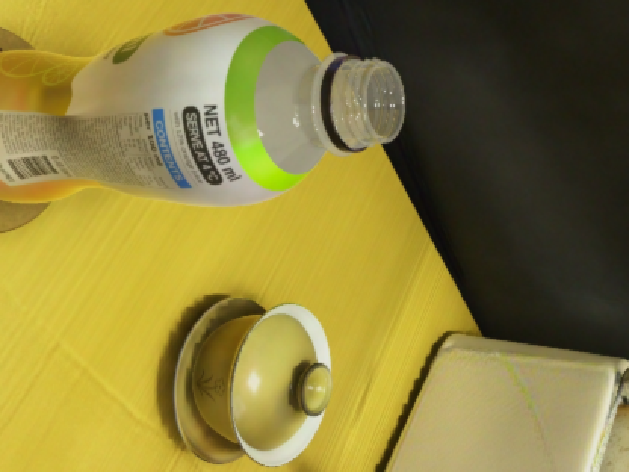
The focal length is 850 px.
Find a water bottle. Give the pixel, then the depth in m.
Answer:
[130,124], 0.284 m

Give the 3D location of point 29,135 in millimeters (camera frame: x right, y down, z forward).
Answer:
(-109, -39, 325)

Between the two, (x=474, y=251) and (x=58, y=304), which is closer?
(x=58, y=304)

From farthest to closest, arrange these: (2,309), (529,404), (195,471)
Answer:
(529,404)
(195,471)
(2,309)

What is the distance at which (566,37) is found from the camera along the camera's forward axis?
1.840ft

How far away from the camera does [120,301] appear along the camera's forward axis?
0.458 meters

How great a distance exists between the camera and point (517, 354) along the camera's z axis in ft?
2.327

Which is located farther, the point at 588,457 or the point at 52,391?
the point at 588,457

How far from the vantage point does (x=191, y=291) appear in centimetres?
50.3

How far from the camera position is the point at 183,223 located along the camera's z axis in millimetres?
496

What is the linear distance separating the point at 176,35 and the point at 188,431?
0.871 ft

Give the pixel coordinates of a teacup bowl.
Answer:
(227,353)

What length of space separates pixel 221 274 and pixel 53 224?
0.130 meters

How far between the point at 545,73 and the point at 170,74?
0.381 metres

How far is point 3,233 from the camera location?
1.306 ft

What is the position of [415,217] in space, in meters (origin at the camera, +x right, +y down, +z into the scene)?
(0.085, -0.016, 0.724)

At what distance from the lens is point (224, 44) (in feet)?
0.891

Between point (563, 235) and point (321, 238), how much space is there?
20.3cm

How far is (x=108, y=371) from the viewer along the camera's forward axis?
453mm
